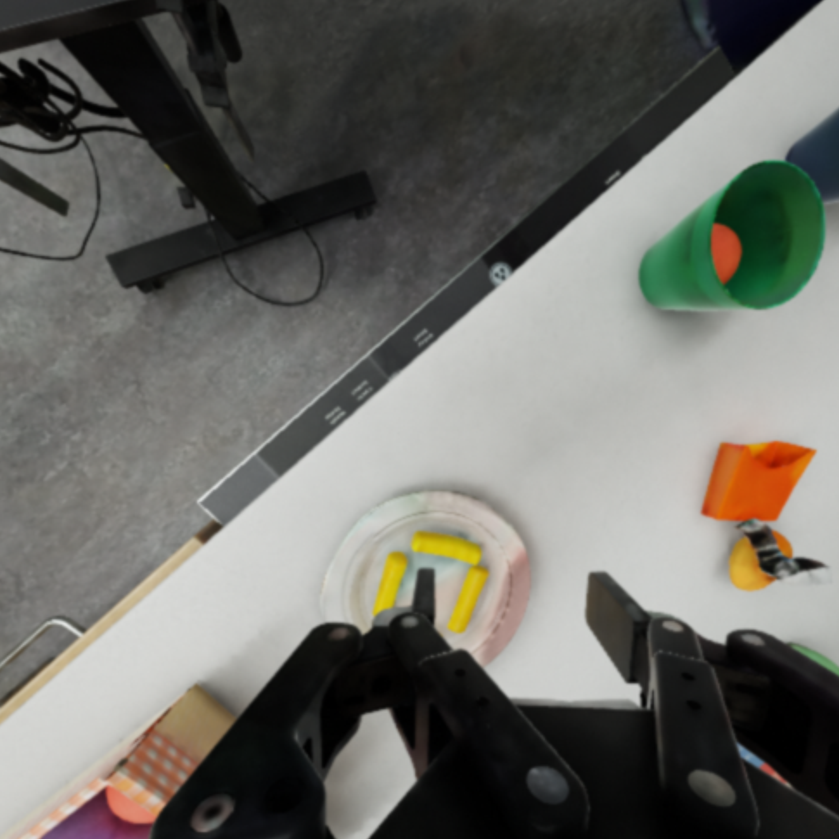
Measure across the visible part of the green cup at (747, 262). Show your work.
True span ≈ 7.7 cm
Opposite edges: (700, 203), (780, 304)
Apparent span = √((780 - 700)² + (304 - 203)²) = 129 px
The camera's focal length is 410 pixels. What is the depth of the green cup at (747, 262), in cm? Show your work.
Depth = focal length · true span / apparent span = 410 · 7.7 / 129 = 24.5 cm
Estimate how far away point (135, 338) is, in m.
1.00
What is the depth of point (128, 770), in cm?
20.0
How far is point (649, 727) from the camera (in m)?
0.08
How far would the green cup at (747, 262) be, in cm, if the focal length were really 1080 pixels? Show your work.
Depth = focal length · true span / apparent span = 1080 · 7.7 / 129 = 64.5 cm
